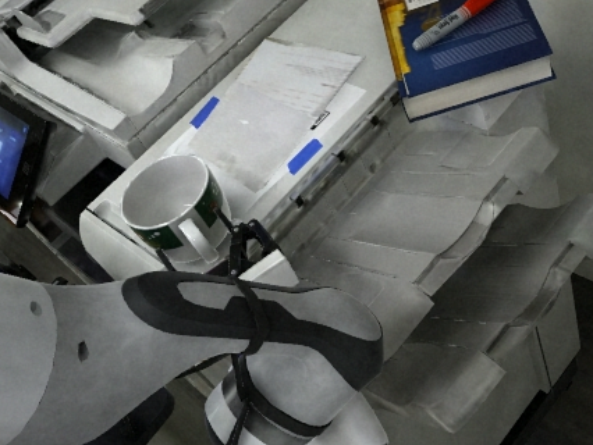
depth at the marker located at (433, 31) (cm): 99.0
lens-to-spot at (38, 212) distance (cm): 152.6
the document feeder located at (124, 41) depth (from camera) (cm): 129.9
